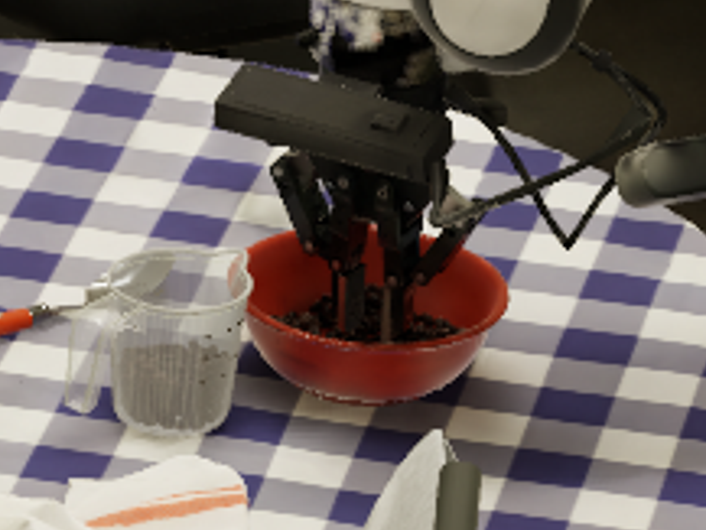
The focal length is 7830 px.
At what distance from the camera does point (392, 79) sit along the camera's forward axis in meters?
4.378

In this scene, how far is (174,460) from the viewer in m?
4.331

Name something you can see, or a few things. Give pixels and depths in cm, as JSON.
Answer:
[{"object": "clear plastic container", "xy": [151, 336], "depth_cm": 437.7}]

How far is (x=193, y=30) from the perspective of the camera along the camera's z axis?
5722mm

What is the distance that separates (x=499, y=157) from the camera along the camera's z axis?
188.16 inches

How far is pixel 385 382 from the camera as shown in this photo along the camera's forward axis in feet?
14.538

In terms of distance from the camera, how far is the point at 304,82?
4365mm

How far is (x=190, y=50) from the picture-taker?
585.3cm

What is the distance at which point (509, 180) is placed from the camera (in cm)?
475.1
